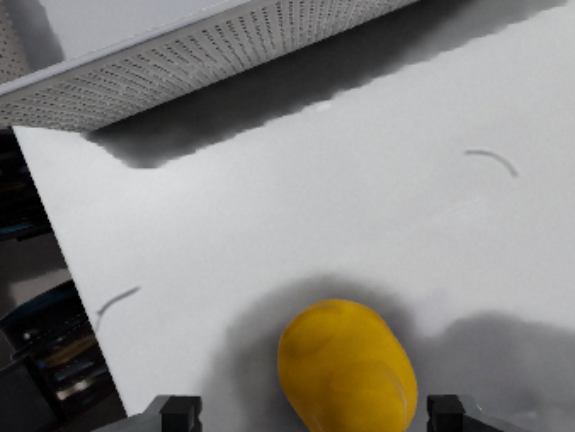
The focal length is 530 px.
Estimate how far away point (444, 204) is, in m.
0.32
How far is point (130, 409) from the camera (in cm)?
31.0
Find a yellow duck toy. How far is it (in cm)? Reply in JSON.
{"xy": [342, 339], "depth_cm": 28.0}
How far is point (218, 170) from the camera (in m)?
0.32
